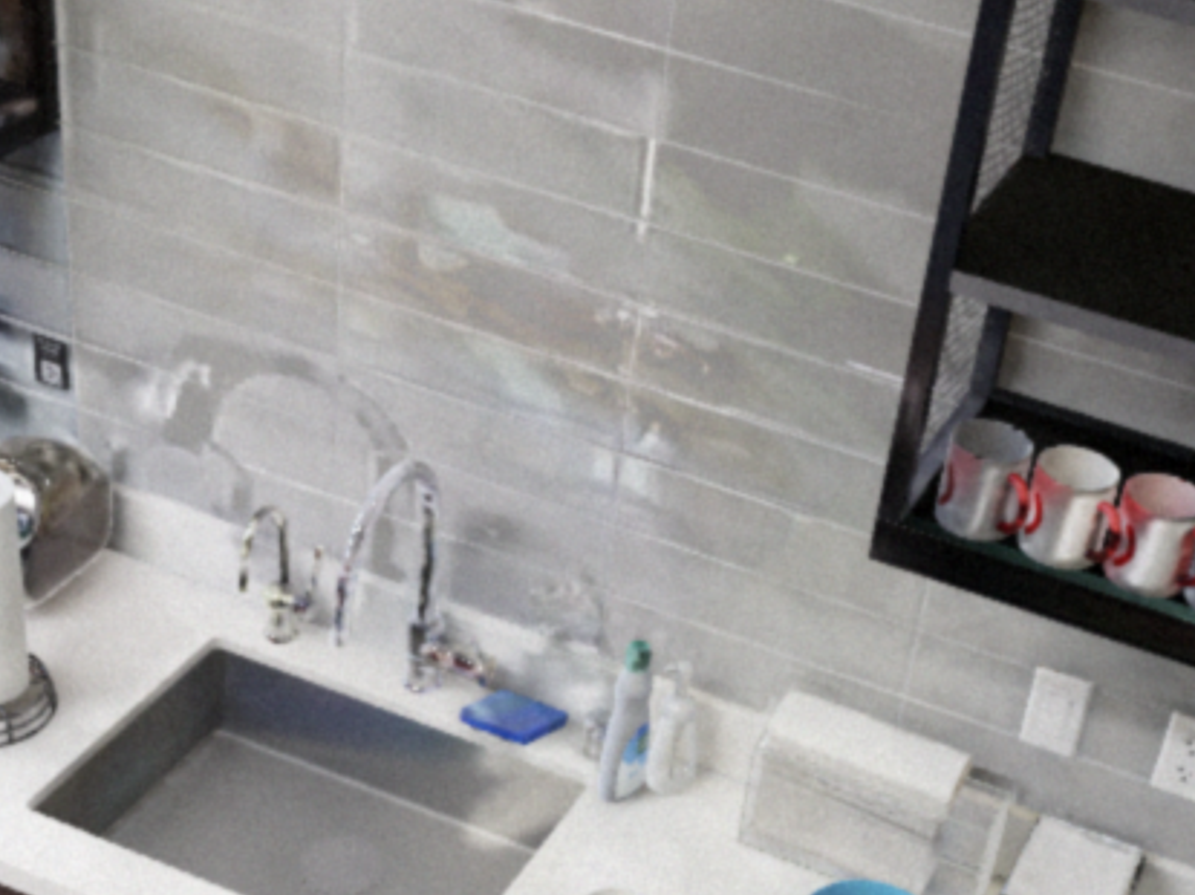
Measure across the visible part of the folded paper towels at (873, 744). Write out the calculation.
True size ~ 23.7 cm
Opposite edges: (778, 707), (960, 779)
Size in pixels = sqrt((960 - 778)**2 + (779 - 707)**2) = 196 px
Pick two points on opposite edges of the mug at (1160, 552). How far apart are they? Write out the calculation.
True size ~ 12.0 cm
Opposite edges: (1149, 597), (1180, 479)
Size in pixels = sqrt((1180 - 1149)**2 + (597 - 479)**2) = 122 px
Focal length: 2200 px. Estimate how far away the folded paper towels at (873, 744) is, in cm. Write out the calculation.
Depth = focal length * true size / size in pixels = 2200 * 23.7 / 196 = 266.0 cm
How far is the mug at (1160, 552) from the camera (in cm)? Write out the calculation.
Depth = focal length * true size / size in pixels = 2200 * 12.0 / 122 = 216.4 cm
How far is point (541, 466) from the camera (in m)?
2.733
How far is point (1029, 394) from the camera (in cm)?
242.2
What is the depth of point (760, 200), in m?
2.427
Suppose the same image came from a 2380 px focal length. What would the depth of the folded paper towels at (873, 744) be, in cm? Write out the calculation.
Depth = focal length * true size / size in pixels = 2380 * 23.7 / 196 = 287.8 cm
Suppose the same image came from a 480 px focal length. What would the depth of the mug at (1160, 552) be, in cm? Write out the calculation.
Depth = focal length * true size / size in pixels = 480 * 12.0 / 122 = 47.2 cm
